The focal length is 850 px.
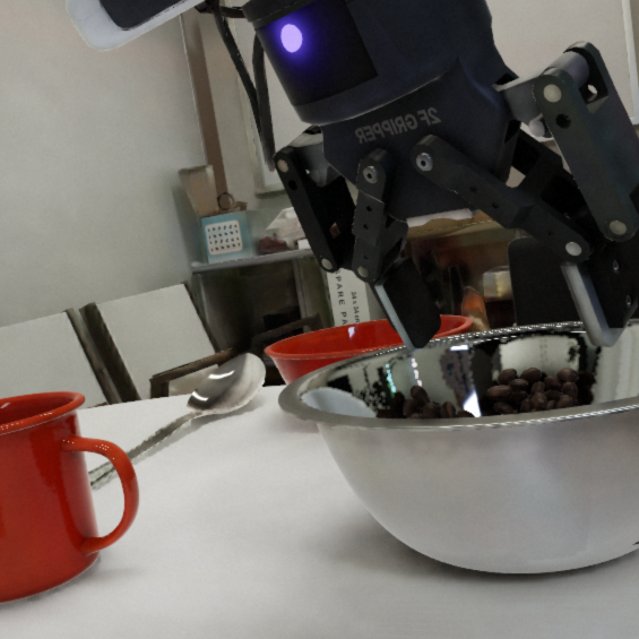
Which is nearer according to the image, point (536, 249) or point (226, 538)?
point (226, 538)

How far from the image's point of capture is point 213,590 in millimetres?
361

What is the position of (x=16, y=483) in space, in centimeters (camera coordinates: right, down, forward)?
(-13.5, 7.3, 37.3)

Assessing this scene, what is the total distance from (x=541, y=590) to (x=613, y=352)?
14.9 centimetres

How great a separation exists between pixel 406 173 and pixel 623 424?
0.117 m

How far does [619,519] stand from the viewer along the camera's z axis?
29.9 cm

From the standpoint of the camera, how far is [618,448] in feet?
0.932

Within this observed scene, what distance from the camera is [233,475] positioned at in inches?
21.03

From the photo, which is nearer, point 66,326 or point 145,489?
point 145,489

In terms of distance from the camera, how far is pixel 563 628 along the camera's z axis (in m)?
0.289

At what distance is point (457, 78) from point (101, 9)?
4.51 inches

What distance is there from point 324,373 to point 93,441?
113 millimetres

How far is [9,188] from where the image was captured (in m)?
2.091

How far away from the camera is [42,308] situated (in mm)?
2153

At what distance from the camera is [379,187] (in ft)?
1.041

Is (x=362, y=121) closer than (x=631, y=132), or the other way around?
(x=631, y=132)

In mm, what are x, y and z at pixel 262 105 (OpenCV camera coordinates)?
(-24, -91, 364)
